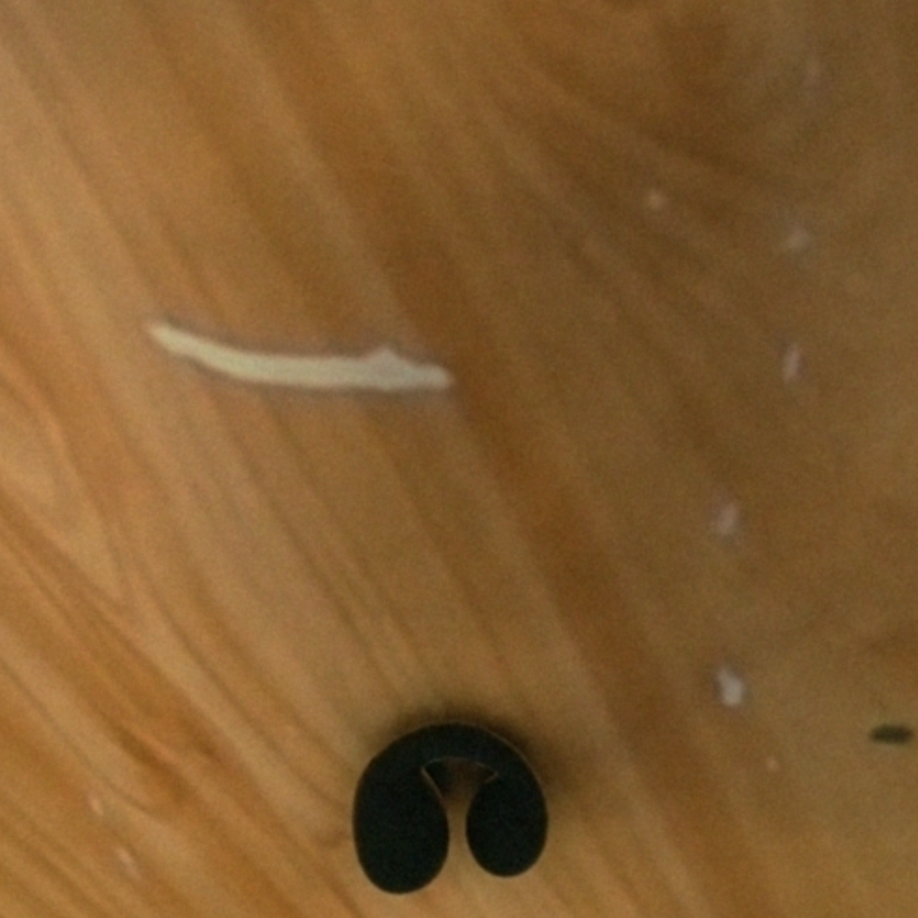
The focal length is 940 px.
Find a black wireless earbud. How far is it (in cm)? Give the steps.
Pixel: (391, 838)
Edges: (351, 819), (542, 789)
Span in pixels = √((542 − 351)² + (819 − 789)²) = 193 px
Physical span ≈ 2.6 cm
Depth = focal length × physical span ÷ span in pixels = 940 × 2.6 ÷ 193 = 12.7 cm
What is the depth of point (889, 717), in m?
0.131
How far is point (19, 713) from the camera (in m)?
0.130
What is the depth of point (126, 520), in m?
0.117
